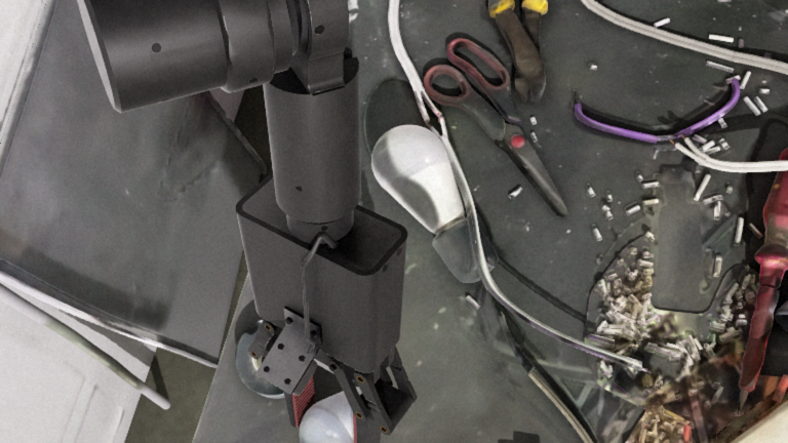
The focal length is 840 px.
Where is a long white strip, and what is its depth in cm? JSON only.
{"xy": [624, 22], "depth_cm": 76.4}
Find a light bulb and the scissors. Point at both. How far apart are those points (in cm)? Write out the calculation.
Light bulb: at (432, 189), depth ≈ 67.9 cm
Scissors: at (506, 136), depth ≈ 73.7 cm
Offset in the image plane ≈ 8.3 cm
Depth offset = 73.7 - 67.9 = 5.8 cm
Distance = √(offset in the image plane² + depth offset²) = √(8.3² + 5.8²) = 10.1 cm
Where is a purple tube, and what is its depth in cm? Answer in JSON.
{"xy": [646, 136], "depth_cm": 72.5}
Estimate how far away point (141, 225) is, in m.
1.223
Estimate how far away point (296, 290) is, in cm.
49.5
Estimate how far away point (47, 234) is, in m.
1.015
